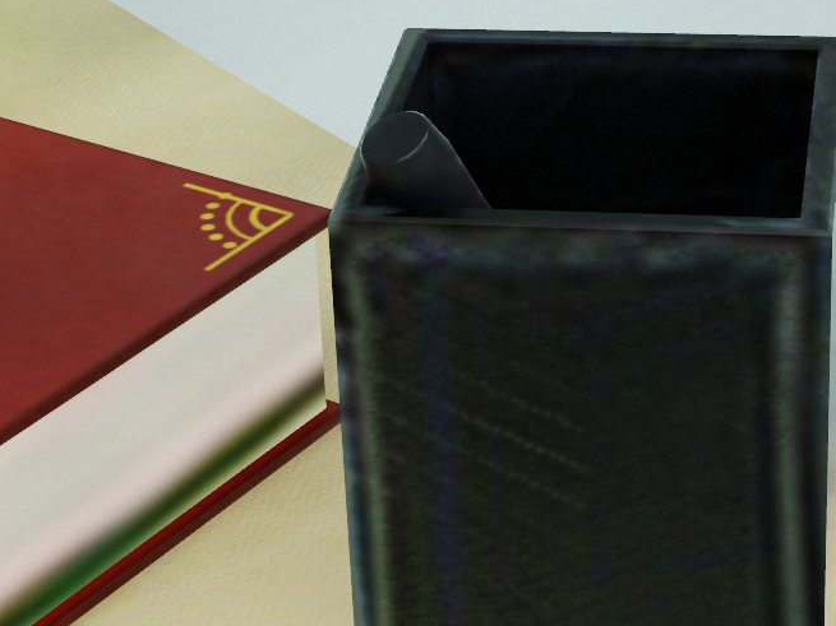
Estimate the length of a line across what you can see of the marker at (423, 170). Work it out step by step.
True size: about 1.6 cm
Endpoints: (379, 199), (455, 151)
Size in the image = sqrt((455 - 379)^2 + (199 - 151)^2) = 90 px
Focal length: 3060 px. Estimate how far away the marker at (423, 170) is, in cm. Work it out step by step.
Depth = focal length * true size / size in the image = 3060 * 1.6 / 90 = 54.4 cm
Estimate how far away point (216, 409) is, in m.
0.690
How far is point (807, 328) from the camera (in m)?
0.544
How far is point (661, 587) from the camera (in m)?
0.575
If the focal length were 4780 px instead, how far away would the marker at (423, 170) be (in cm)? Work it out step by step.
Depth = focal length * true size / size in the image = 4780 * 1.6 / 90 = 85.0 cm
